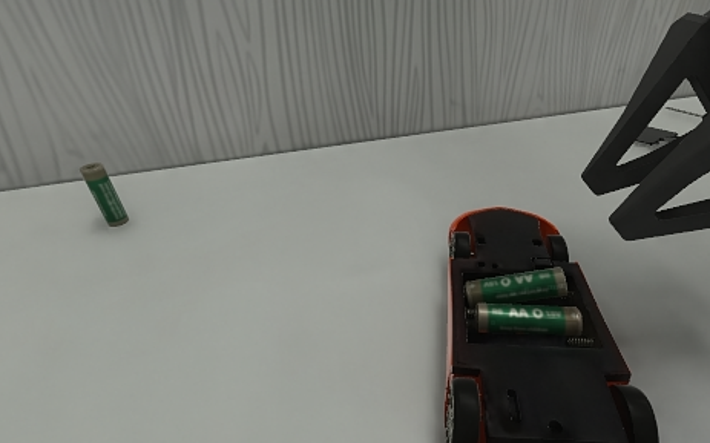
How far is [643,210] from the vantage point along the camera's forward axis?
13.3 cm

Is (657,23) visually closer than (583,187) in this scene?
No

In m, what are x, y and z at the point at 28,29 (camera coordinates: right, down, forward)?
(-0.248, -0.154, 0.347)

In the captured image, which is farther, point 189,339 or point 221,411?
point 189,339

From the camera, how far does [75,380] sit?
0.726 feet

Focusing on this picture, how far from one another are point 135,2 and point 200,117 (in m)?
0.10

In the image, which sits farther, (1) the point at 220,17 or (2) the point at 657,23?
(2) the point at 657,23

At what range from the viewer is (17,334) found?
253 millimetres

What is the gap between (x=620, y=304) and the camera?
0.21 m

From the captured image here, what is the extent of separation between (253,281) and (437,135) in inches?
10.81

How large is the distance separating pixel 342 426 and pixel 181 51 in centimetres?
34.3

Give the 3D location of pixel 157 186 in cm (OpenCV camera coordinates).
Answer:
(-17.1, -3.5, 38.7)

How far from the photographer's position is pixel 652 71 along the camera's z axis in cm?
14.2

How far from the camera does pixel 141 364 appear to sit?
8.83 inches

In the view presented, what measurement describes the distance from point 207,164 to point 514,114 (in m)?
0.36

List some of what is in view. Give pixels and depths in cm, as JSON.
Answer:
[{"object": "green battery", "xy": [503, 318], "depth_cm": 17.5}]

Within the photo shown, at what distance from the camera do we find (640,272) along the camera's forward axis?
0.23 meters

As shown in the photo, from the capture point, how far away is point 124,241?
31.8 centimetres
